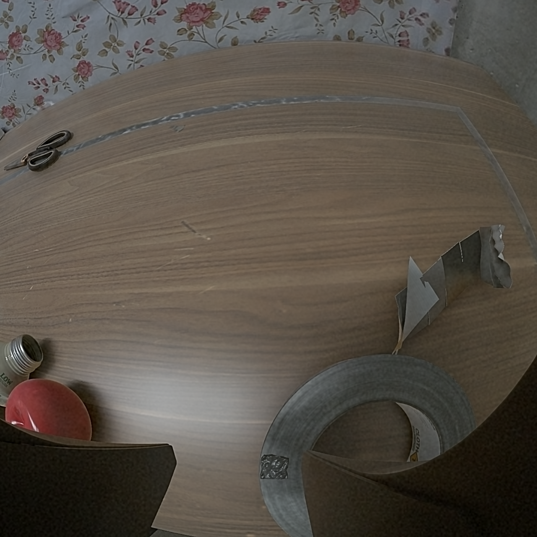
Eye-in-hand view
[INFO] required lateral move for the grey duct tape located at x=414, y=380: right
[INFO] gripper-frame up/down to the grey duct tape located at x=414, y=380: 0.2 in up
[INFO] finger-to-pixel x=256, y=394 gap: 4.0 in
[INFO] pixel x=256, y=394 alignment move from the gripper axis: 0.1 in right and 1.4 in down
